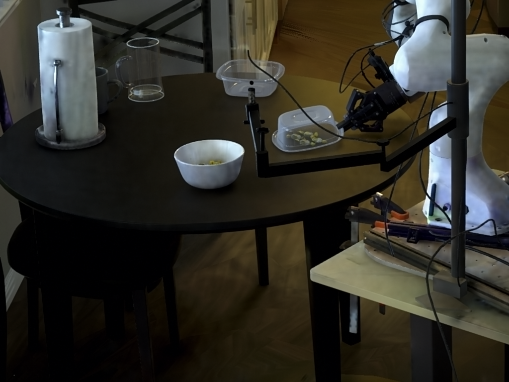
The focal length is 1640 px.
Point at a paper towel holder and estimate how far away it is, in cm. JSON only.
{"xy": [60, 143], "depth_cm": 404.4}
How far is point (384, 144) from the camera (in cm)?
285.0
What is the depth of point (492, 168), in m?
5.82
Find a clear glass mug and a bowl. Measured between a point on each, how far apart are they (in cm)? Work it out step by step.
Clear glass mug: pixel (149, 82), depth ~ 434.3 cm
Bowl: pixel (191, 154), depth ~ 383.2 cm
Gap across the image ~ 24.1 cm
Depth gap = 434.3 - 383.2 = 51.1 cm
Total distance = sqrt(gap across the image**2 + depth gap**2) = sqrt(24.1**2 + 51.1**2) = 56.5 cm
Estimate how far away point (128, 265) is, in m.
4.09
